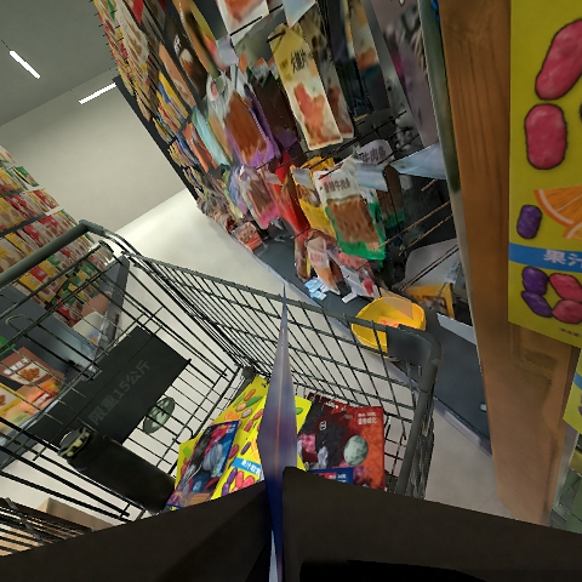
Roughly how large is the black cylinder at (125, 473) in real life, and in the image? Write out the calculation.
True size: about 16.7 cm
Endpoints: (97, 456), (167, 500)
Size in pixels = sqrt((167 - 97)^2 + (500 - 456)^2) = 83 px
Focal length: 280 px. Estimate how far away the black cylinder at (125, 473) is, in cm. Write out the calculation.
Distance = focal length * true size / size in pixels = 280 * 16.7 / 83 = 56.3 cm
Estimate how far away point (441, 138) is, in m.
0.214
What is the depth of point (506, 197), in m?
0.207
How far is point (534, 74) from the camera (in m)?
0.140
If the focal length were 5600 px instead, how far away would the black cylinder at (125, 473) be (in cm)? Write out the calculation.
Distance = focal length * true size / size in pixels = 5600 * 16.7 / 83 = 1126.7 cm
